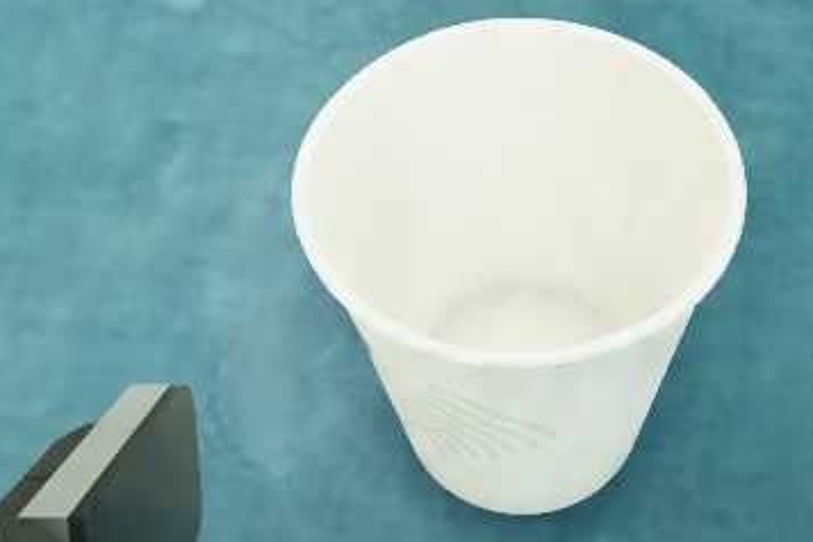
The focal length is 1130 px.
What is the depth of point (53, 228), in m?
0.29
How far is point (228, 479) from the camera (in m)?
0.25
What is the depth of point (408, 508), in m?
0.24
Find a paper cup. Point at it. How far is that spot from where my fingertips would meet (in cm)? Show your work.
Where the fingertips would meet: at (523, 429), depth ≈ 15.2 cm
Paper cup: at (456, 269), depth ≈ 25.6 cm
Ahead = object depth - fingertip depth = 25.6 - 15.2 = 10.4 cm
Right of the fingertips ≈ -1.1 cm
Down from the fingertips ≈ -1.5 cm
Total distance = √(ahead² + right² + down²) = √(10.4² + (-1.1)² + (-1.5)²) = 10.6 cm
